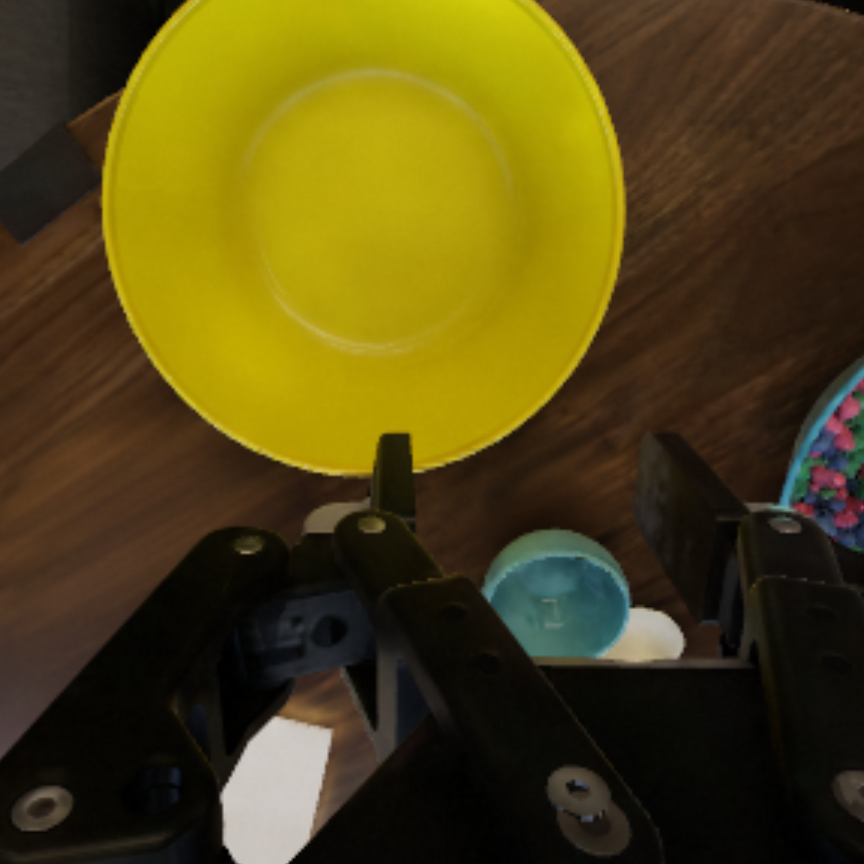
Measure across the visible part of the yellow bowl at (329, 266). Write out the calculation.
True size ≈ 17.6 cm
Edge pixels: (102, 203), (625, 203)
Size in the image = 625 - 102 = 523 px
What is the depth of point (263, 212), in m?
0.322
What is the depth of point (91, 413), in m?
0.361
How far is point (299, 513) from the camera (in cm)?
36.5
